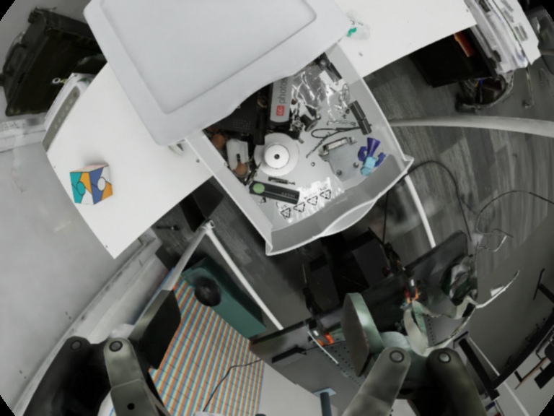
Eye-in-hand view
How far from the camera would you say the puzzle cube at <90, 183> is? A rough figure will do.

29 cm

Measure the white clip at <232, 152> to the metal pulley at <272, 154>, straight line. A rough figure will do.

4 cm

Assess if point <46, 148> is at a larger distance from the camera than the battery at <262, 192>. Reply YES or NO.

YES

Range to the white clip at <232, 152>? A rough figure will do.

20 cm

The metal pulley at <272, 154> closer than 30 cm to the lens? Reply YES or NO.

YES

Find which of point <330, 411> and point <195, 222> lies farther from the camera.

Point <195, 222>

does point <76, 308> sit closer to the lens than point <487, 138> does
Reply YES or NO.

YES

